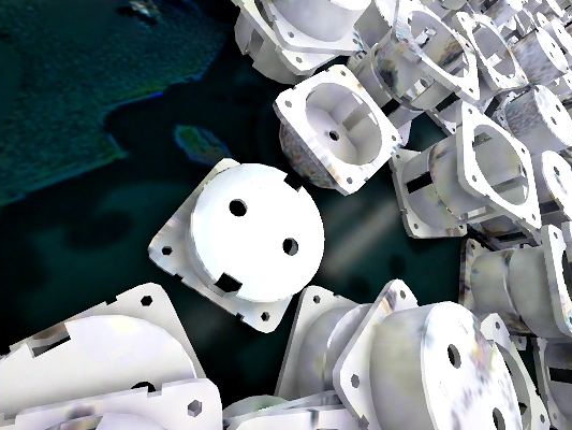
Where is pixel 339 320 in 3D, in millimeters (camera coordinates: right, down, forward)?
(16, 31, 85)

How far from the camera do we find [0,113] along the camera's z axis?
7.8 cm

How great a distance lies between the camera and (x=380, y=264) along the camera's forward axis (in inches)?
4.86

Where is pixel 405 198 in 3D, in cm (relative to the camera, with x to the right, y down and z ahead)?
(5.8, -0.8, 13.9)

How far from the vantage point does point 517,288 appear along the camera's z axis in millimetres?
124

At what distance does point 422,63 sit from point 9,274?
150 millimetres

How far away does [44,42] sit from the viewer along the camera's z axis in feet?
0.293

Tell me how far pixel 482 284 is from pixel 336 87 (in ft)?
0.371

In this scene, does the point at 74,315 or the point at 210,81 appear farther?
the point at 210,81

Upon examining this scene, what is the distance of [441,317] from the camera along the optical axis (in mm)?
74

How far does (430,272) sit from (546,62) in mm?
185

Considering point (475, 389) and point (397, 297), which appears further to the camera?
point (397, 297)

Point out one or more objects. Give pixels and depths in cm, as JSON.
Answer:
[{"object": "white flanged housing", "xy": [492, 161], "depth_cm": 13.8}]

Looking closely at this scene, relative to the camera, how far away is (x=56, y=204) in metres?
0.078

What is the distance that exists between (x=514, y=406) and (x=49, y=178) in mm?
141

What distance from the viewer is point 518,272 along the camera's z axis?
4.96 inches

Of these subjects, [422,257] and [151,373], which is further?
[422,257]

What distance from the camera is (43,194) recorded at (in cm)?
7.7
